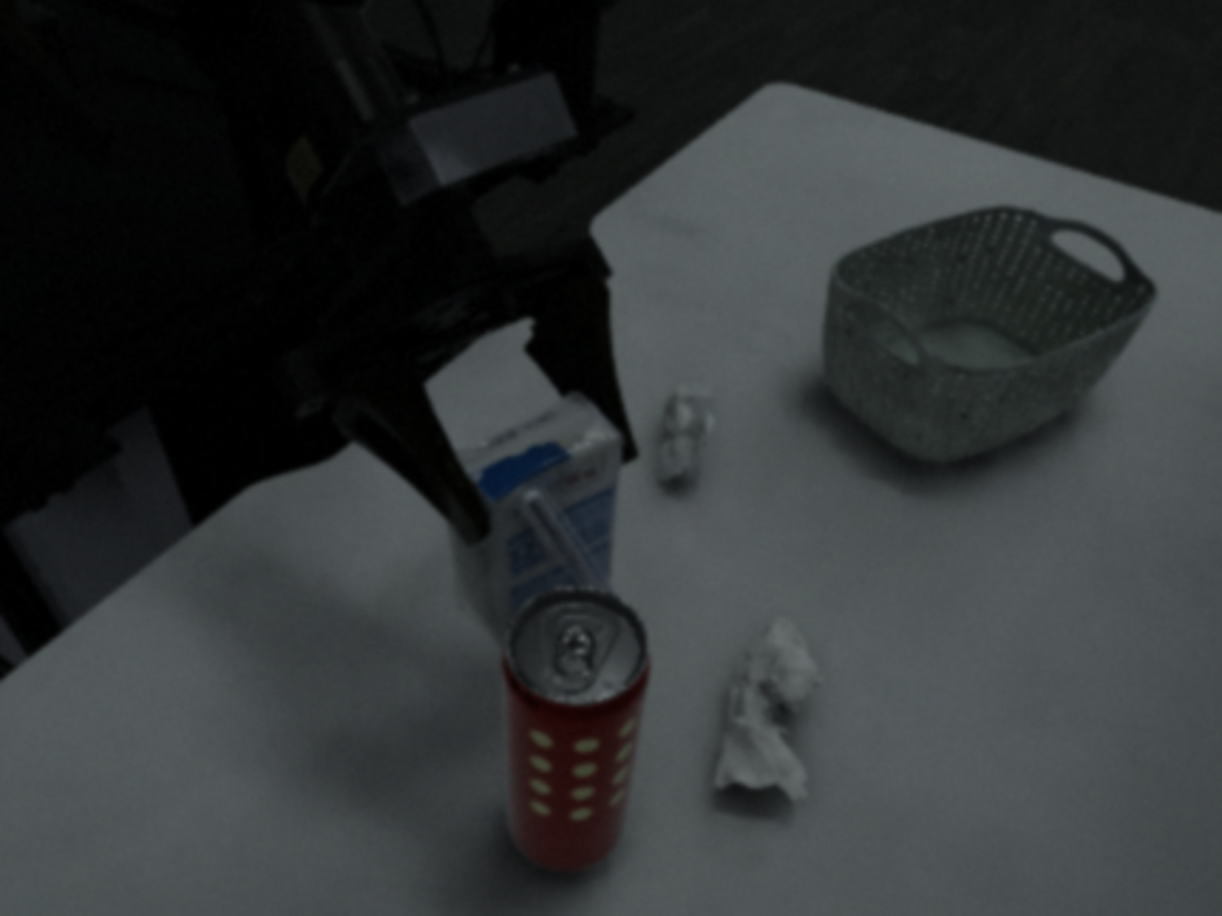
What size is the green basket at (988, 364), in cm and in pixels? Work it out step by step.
Actual span ≈ 23.5 cm
Edge pixels: (828, 383), (1139, 266)
Span in the image = sqrt((1139 - 828)^2 + (383 - 266)^2) = 332 px
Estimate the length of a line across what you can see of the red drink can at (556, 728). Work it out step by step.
Actual span ≈ 5.3 cm
Edge pixels: (505, 728), (640, 728)
Span in the image = 640 - 505 = 135 px
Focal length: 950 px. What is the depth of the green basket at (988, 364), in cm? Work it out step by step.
Depth = focal length * actual span / span in the image = 950 * 23.5 / 332 = 67.2 cm
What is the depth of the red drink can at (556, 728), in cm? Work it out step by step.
Depth = focal length * actual span / span in the image = 950 * 5.3 / 135 = 37.3 cm
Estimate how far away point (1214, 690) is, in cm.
55.0
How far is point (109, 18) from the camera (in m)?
1.082
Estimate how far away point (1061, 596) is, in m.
0.590
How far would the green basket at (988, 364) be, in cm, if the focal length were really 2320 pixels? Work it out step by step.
Depth = focal length * actual span / span in the image = 2320 * 23.5 / 332 = 164.2 cm
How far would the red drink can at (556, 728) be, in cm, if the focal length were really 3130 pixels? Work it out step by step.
Depth = focal length * actual span / span in the image = 3130 * 5.3 / 135 = 122.9 cm
